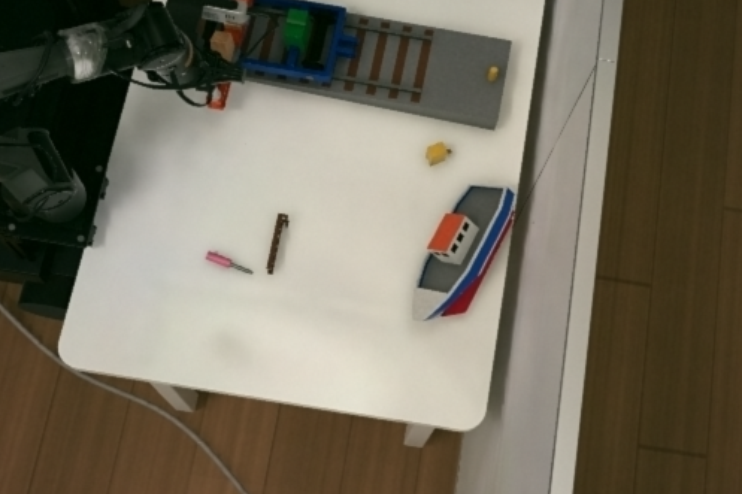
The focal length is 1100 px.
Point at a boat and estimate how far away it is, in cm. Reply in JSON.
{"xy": [475, 223], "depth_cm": 157.9}
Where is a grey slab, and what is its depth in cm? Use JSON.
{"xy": [421, 52], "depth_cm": 167.6}
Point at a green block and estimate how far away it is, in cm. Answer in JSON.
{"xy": [299, 35], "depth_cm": 160.0}
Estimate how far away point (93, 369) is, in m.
1.508
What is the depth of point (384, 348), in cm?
156.1
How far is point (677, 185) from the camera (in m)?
2.507
